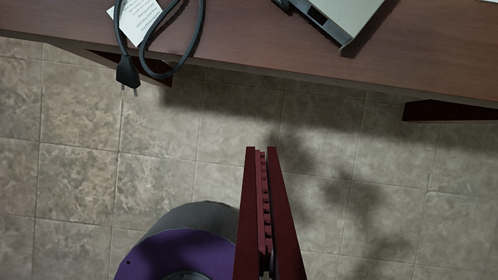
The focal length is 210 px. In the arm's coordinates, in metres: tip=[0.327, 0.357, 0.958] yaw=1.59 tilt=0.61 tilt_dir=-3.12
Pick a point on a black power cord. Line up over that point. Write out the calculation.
Black power cord: at (143, 44)
Going straight down, the gripper lands at: (250, 126)
Gap right in the image ≈ -0.116 m
Gap up in the image ≈ 0.102 m
Image right, in the arm's axes = (cos(yaw), sin(yaw)) = (cos(1.59), sin(1.59)) = (-0.019, 1.000)
Image up, in the arm's axes = (-sin(yaw), cos(yaw)) = (-1.000, -0.019)
Move = gap right × image right + gap up × image up = -0.116 × (-0.019, 1.000) + 0.102 × (-1.000, -0.019) = (-0.100, -0.118) m
New position = tip + move = (0.327, 0.357) + (-0.100, -0.118) = (0.227, 0.239) m
Length of the move = √((-0.100)² + (-0.118)²) = 0.155 m
Lined up already (within 0.02 m)? 0.155 ≥ 0.02, so no
